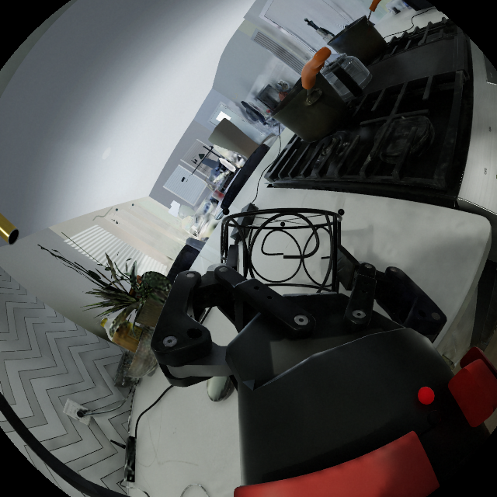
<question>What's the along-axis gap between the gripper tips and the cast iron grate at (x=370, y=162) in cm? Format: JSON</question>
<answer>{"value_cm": 11.0}</answer>
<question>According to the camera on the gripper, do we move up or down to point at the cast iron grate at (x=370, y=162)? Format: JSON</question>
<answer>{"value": "up"}</answer>
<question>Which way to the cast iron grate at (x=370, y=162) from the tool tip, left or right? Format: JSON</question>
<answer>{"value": "right"}</answer>
